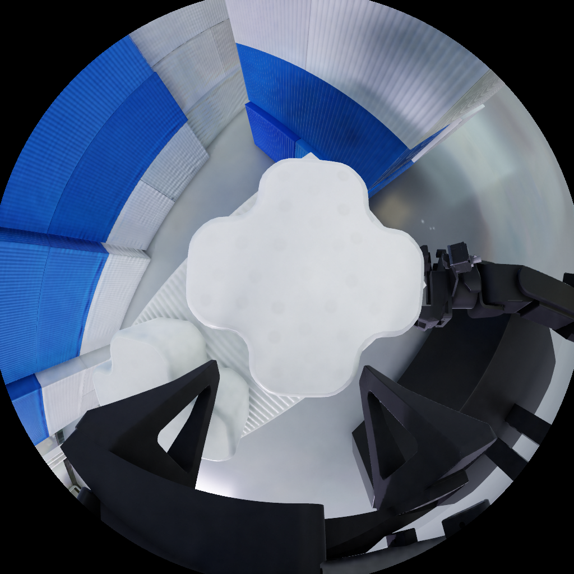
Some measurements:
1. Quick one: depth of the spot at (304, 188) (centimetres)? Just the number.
9.5
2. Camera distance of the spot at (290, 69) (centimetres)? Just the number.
15.4
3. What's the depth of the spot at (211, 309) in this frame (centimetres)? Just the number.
9.8
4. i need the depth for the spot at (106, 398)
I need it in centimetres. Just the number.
10.3
